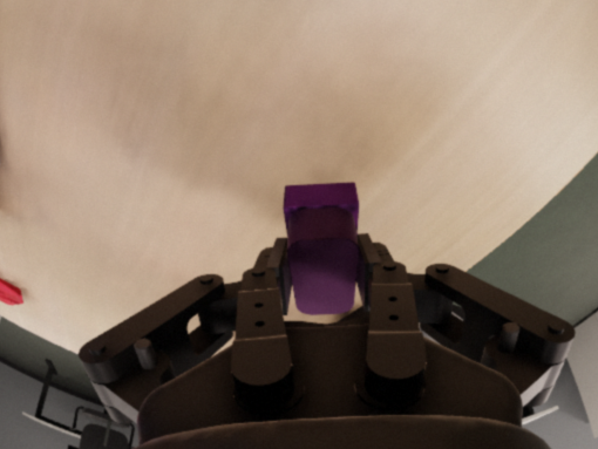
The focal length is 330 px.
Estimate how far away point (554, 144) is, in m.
0.19
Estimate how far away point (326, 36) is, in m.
0.15
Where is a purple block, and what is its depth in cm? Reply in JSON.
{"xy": [333, 259], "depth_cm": 12.9}
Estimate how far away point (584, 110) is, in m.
0.17
